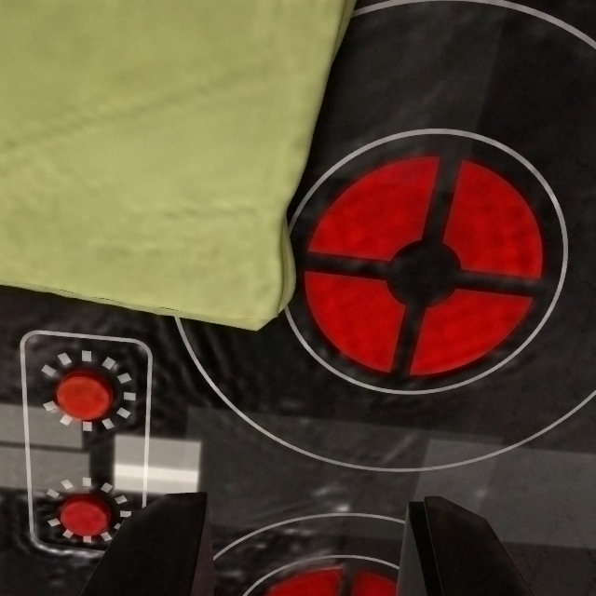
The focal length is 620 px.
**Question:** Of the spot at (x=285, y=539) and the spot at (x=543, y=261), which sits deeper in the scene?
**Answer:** the spot at (x=285, y=539)

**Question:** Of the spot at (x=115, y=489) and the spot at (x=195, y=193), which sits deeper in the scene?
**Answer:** the spot at (x=115, y=489)

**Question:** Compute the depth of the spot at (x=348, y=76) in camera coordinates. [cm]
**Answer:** 11.5 centimeters

